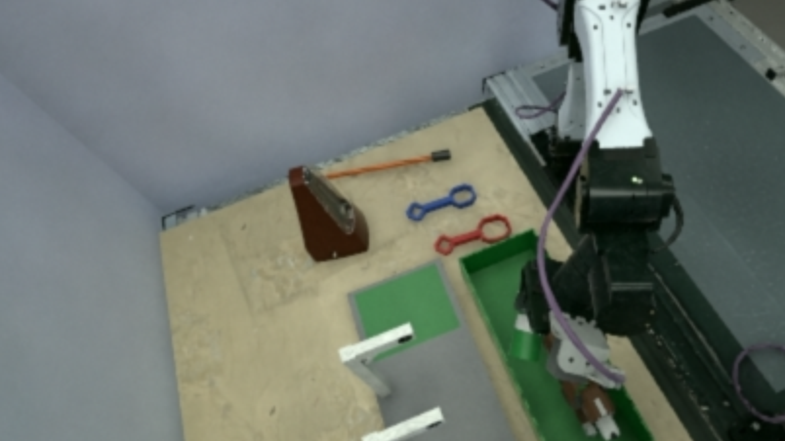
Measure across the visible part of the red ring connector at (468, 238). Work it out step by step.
Physical size ≈ 14.4 cm
Edge pixels: (436, 251), (509, 223)
Size in the image = √((509 − 436)² + (251 − 223)²) = 78 px
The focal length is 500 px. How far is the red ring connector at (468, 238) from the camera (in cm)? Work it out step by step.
Depth = focal length × physical size / size in the image = 500 × 14.4 / 78 = 92.3 cm
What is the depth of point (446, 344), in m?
0.809
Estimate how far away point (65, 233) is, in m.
0.711
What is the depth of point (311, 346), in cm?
84.0
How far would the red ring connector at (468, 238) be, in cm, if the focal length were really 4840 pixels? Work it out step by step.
Depth = focal length × physical size / size in the image = 4840 × 14.4 / 78 = 893.5 cm
